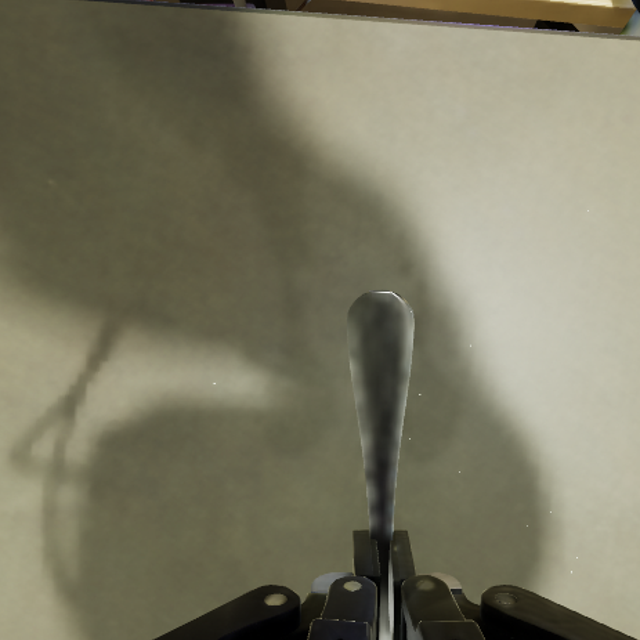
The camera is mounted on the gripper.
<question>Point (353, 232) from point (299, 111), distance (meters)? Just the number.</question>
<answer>0.073</answer>
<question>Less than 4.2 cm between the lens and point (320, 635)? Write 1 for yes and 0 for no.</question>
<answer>0</answer>
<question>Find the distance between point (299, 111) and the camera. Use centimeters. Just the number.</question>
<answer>27.9</answer>
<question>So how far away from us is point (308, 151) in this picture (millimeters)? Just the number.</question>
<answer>274</answer>
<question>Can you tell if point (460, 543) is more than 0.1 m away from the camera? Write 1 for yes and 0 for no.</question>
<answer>1</answer>
